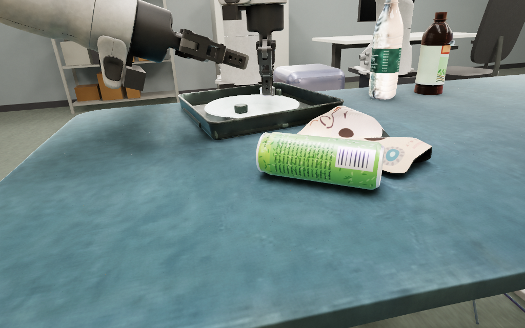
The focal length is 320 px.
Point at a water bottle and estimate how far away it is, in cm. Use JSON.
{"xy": [388, 35], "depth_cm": 72.2}
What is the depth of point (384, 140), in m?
0.461
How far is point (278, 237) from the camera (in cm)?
30.2
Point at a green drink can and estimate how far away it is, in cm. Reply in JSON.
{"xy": [331, 158], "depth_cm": 36.5}
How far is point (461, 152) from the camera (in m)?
0.472
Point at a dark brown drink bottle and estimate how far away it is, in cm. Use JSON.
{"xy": [434, 62], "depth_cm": 78.2}
